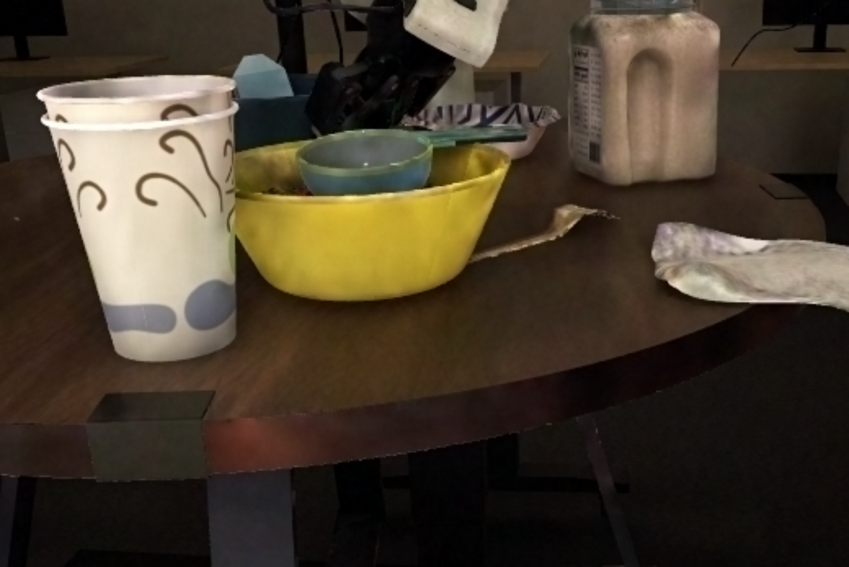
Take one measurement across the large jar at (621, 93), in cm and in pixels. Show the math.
Physical size ≈ 12.3 cm
Endpoints: (568, 93), (717, 93)
Apparent size = 717 − 568 = 149 px
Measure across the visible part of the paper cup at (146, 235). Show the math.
Physical size ≈ 11.4 cm
Endpoints: (140, 122), (154, 361)
Apparent size = √((154 − 140)² + (361 − 122)²) = 239 px
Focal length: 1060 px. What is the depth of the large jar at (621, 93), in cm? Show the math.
Distance = focal length × physical size ÷ apparent size = 1060 × 12.3 ÷ 149 = 87.5 cm
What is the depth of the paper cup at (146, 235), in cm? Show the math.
Distance = focal length × physical size ÷ apparent size = 1060 × 11.4 ÷ 239 = 50.6 cm
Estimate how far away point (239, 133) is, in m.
0.912
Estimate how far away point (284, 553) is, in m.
0.647
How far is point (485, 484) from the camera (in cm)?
166.4
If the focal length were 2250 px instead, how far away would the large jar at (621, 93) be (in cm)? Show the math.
Distance = focal length × physical size ÷ apparent size = 2250 × 12.3 ÷ 149 = 185.7 cm
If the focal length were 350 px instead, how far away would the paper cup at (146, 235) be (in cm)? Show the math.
Distance = focal length × physical size ÷ apparent size = 350 × 11.4 ÷ 239 = 16.7 cm
